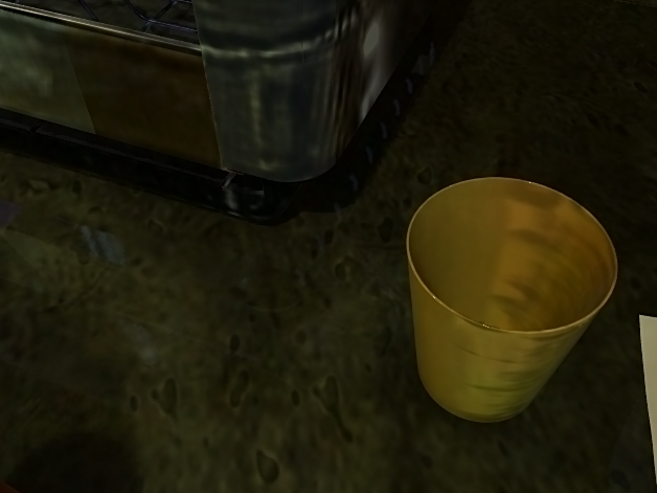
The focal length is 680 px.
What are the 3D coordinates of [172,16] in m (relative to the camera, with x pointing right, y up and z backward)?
(-0.115, 0.170, -0.493)

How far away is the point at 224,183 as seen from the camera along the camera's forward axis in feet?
1.142

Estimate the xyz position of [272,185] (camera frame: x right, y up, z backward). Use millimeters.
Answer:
(-29, 31, -345)

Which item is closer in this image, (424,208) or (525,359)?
(525,359)

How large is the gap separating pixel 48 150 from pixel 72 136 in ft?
0.056

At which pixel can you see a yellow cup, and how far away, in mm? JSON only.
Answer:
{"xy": [536, 252], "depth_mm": 298}

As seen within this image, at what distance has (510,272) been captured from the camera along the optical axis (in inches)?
12.29

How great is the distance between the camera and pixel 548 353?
9.74 inches

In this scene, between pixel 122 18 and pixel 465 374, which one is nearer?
pixel 465 374

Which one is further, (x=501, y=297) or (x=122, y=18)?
(x=122, y=18)

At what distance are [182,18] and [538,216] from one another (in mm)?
322

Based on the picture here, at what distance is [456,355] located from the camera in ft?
0.852

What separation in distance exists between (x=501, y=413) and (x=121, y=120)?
0.228 m

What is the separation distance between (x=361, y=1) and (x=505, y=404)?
7.21 inches

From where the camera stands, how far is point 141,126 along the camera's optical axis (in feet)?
1.101

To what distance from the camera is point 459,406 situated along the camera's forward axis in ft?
0.965

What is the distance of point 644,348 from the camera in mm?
326

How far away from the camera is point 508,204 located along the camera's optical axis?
29.0 cm
